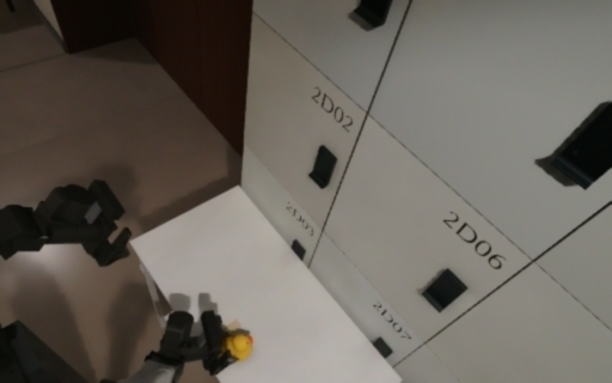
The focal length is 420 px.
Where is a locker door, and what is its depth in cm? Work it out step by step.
Location: (448, 267)
Edge pixels: (343, 180), (479, 301)
Span in pixels = sqrt((479 - 343)^2 + (301 - 180)^2) = 182 px
Actual span ≈ 37.6 cm
Distance from the camera = focal length * actual span / span in pixels = 420 * 37.6 / 182 = 86.8 cm
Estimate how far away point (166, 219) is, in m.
2.18
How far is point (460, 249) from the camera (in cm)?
76.7
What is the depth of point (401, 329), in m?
1.06
